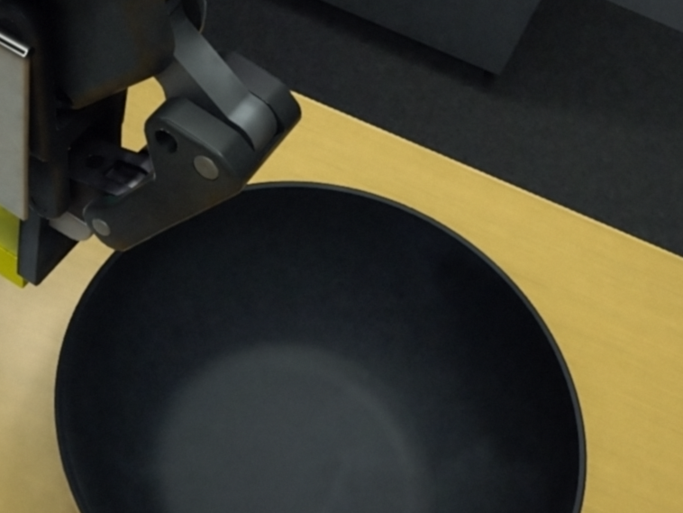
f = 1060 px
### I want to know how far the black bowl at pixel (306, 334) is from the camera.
0.41 m

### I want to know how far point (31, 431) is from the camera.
0.37 m

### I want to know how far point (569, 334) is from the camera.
0.46 m

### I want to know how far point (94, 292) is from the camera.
0.33 m

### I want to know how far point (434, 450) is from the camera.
0.40 m

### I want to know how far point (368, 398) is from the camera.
0.41 m

